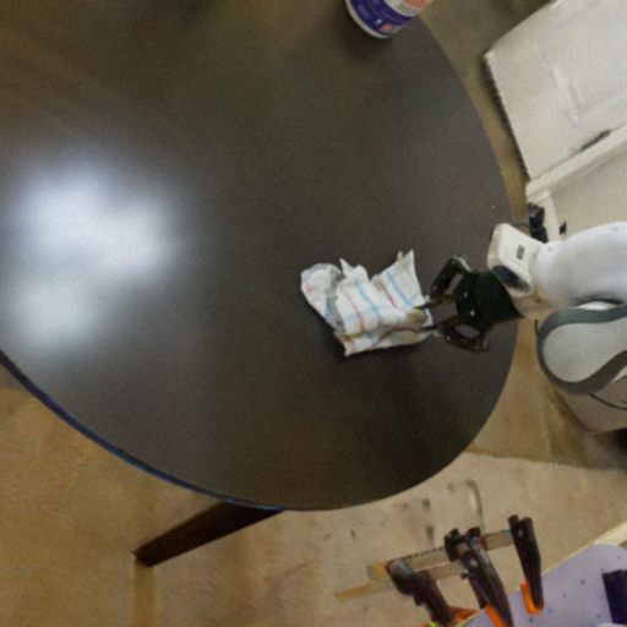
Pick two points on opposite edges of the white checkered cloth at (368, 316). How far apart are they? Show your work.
True size ≈ 11.6 cm
Opposite edges: (359, 265), (374, 348)
Size in pixels = √((374 − 359)² + (348 − 265)²) = 84 px
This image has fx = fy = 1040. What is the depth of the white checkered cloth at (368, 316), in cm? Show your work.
Depth = focal length × true size ÷ size in pixels = 1040 × 11.6 ÷ 84 = 143.6 cm
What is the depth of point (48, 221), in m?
1.177
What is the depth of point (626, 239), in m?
1.192
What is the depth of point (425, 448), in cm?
141.4
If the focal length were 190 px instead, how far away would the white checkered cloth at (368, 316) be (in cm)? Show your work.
Depth = focal length × true size ÷ size in pixels = 190 × 11.6 ÷ 84 = 26.2 cm
